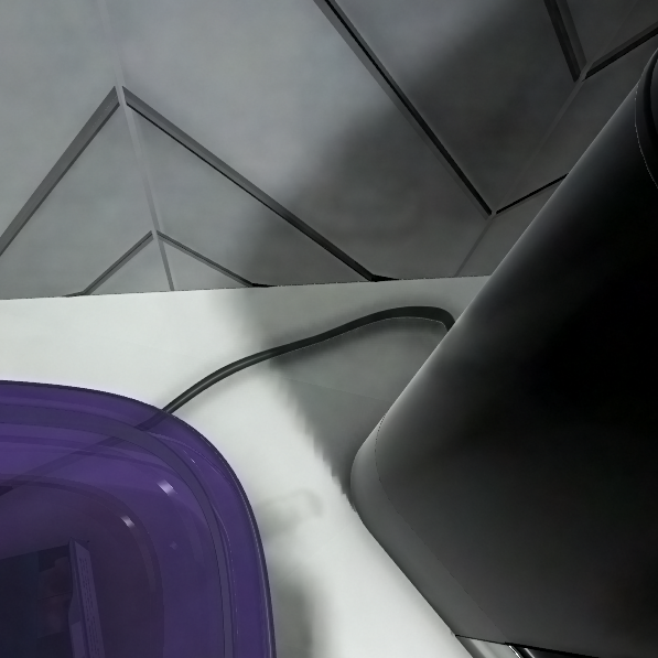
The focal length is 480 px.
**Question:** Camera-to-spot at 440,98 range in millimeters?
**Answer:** 181

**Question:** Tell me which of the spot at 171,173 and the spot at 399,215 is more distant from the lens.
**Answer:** spot at 399,215

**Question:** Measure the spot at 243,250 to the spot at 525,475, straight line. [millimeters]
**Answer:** 165

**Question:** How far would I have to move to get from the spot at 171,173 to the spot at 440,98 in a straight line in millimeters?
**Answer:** 97

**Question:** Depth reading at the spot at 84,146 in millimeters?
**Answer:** 166

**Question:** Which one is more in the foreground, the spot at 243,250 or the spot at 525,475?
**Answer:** spot at 525,475

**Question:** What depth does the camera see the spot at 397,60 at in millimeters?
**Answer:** 166

